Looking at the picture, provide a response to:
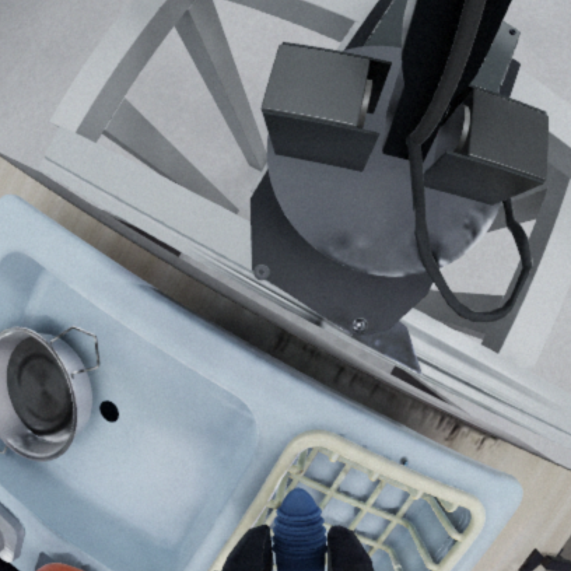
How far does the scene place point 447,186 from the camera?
15.7 cm

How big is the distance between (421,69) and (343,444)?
0.171 meters

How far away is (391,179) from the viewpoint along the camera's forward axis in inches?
6.61

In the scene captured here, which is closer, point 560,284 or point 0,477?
point 0,477

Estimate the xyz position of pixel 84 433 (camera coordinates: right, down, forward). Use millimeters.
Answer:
(-156, 115, 261)

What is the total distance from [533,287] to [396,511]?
0.691 feet

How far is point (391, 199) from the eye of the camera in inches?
6.61

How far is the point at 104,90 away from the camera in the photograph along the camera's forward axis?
30.9 cm

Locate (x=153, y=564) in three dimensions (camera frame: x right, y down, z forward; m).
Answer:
(-0.099, 0.205, 0.225)

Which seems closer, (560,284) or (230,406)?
(230,406)

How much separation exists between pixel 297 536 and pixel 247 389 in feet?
0.262

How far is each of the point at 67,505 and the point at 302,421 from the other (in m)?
0.204

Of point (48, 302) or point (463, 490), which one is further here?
point (48, 302)

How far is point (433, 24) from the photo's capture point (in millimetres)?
84

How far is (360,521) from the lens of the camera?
23.6 centimetres

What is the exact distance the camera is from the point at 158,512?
25.5 centimetres

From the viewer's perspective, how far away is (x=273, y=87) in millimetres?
124
